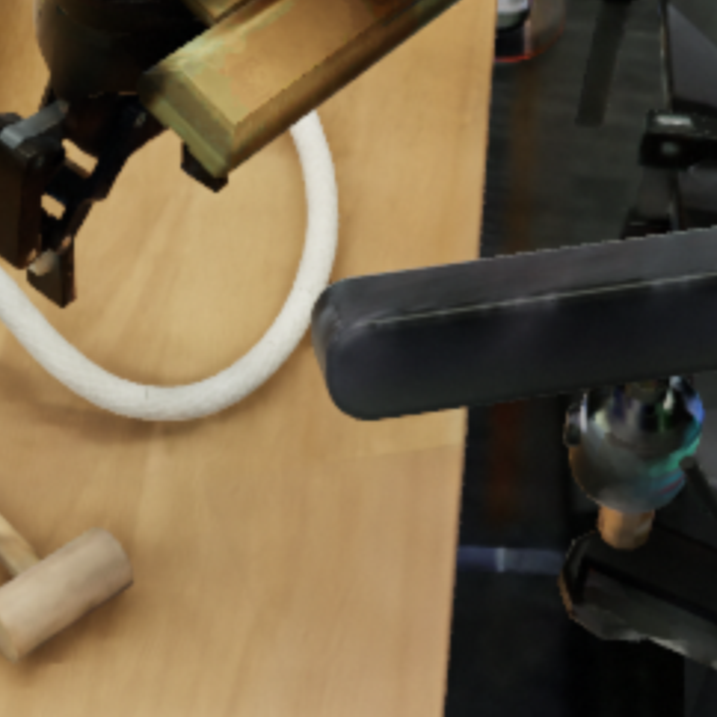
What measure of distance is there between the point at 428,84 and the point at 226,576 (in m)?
0.32

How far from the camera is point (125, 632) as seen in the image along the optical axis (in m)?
1.07

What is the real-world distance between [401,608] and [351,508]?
0.06 meters

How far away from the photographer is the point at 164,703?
3.463ft

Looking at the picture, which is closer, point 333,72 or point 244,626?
point 333,72

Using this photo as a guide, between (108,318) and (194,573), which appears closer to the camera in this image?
(194,573)

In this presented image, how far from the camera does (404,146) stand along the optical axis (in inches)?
49.57

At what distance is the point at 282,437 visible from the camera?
114.4cm

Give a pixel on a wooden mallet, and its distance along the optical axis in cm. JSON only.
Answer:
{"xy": [31, 599], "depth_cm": 104.8}

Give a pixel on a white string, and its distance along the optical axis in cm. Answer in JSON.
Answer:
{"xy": [25, 321], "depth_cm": 110.7}

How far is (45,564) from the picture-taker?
1060 millimetres

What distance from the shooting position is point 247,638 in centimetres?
107.8

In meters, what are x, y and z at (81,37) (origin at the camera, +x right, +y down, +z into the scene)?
(-0.101, -0.117, 0.898)

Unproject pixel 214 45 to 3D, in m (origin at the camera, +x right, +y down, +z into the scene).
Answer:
(-0.050, -0.108, 0.849)

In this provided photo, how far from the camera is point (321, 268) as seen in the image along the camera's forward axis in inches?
46.75

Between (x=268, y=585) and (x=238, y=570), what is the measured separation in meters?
0.01

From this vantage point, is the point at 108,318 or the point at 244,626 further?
the point at 108,318

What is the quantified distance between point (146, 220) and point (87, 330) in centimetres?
7.4

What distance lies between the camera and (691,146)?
1239mm
